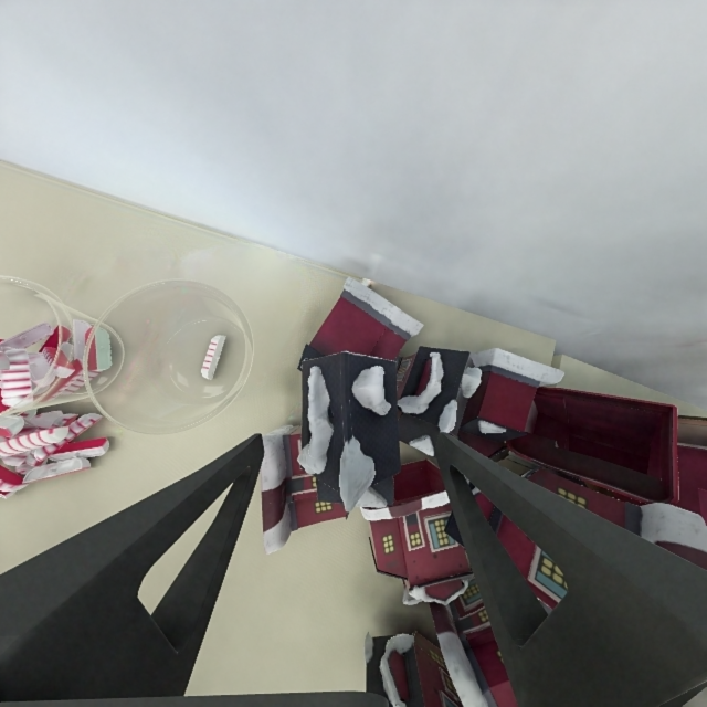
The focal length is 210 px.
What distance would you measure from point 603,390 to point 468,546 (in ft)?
1.098

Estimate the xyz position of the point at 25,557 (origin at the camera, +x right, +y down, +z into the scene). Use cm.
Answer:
(-32.5, 20.2, 20.6)

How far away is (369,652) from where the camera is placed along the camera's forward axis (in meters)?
0.189

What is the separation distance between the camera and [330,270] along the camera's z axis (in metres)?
0.279

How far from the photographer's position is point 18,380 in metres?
0.178

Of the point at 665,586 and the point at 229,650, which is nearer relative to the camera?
the point at 665,586

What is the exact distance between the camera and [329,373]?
101 mm

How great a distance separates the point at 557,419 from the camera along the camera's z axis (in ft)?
0.768

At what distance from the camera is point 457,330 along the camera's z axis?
27.8 cm

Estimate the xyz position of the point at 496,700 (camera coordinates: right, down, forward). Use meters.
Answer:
(0.098, 0.239, 0.143)

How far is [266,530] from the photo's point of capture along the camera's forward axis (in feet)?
0.525

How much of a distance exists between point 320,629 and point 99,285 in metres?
0.461

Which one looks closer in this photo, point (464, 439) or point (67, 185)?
point (464, 439)

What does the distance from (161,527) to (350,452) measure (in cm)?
5.7

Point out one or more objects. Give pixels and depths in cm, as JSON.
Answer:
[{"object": "red-white half-cylinders", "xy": [64, 466], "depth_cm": 21.2}, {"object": "clear plastic bowl", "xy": [151, 338], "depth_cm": 23.1}, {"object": "striped half-cylinder", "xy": [10, 445], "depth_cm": 19.1}]

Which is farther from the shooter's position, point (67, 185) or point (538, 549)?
point (67, 185)

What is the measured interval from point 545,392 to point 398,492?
0.605 feet

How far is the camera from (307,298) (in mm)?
270
